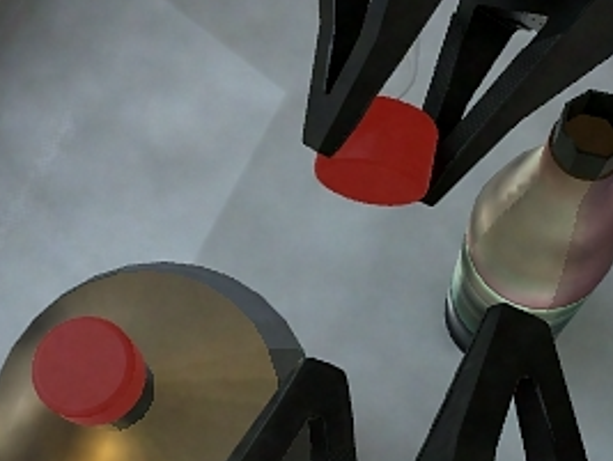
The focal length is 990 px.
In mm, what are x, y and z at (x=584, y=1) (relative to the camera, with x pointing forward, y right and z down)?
(250, 71, -59)

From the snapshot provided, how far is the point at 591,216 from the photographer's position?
0.37 meters

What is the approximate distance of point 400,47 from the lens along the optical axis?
0.807 feet

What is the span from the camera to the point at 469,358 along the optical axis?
0.20m

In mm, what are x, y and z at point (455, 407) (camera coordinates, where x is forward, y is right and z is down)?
(187, 28, 34)

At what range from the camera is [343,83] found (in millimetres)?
255

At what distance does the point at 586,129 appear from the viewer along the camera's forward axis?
1.144 ft

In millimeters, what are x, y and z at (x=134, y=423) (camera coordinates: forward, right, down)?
(345, -59, 66)

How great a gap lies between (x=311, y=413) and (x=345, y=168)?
6.5cm

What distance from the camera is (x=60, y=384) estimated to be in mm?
308

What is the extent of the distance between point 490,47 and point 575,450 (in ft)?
0.46

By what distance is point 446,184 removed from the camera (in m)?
0.27

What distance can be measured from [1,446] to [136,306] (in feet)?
0.24

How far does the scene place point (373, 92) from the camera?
9.94 inches

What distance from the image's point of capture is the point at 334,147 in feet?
0.85
